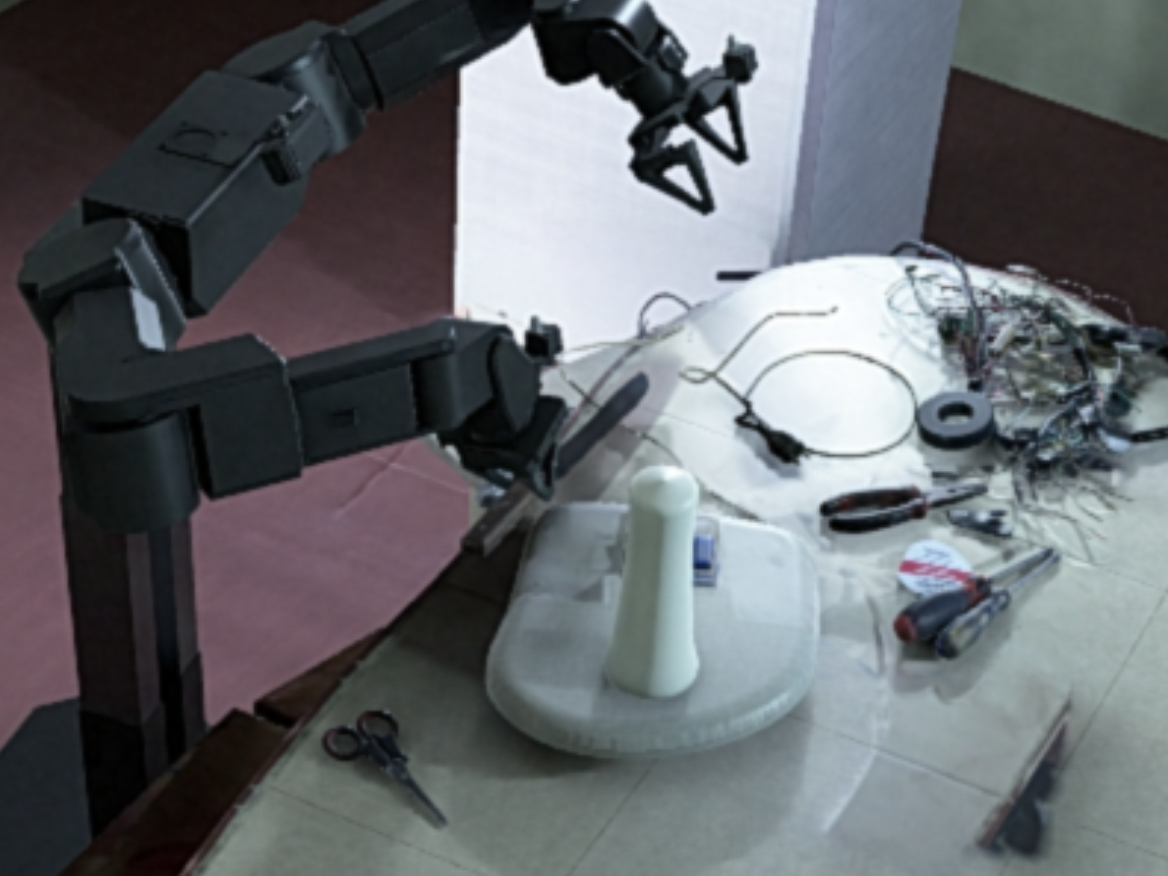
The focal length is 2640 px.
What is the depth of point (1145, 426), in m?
2.583
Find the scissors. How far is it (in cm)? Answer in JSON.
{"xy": [381, 753], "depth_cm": 216.0}
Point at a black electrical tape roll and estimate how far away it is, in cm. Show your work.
Pixel: (957, 440)
Opposite edges: (918, 420), (993, 420)
Size in the image = 993 − 918 = 75 px
Physical size ≈ 7.2 cm
Depth = focal length × physical size ÷ size in the image = 2640 × 7.2 ÷ 75 = 253.4 cm
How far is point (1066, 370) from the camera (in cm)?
262.9
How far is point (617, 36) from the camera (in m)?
2.469
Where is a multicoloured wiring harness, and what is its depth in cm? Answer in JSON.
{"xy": [1095, 334], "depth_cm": 266.2}
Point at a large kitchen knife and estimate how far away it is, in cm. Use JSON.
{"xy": [638, 390], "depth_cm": 245.0}
